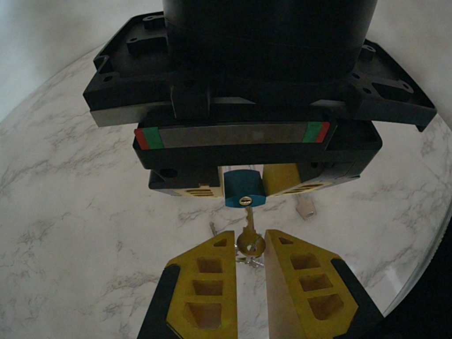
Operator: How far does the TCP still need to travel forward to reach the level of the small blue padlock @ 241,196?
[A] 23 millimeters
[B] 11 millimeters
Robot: [A] 23 millimeters
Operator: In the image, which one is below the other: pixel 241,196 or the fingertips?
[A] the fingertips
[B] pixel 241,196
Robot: [A] the fingertips
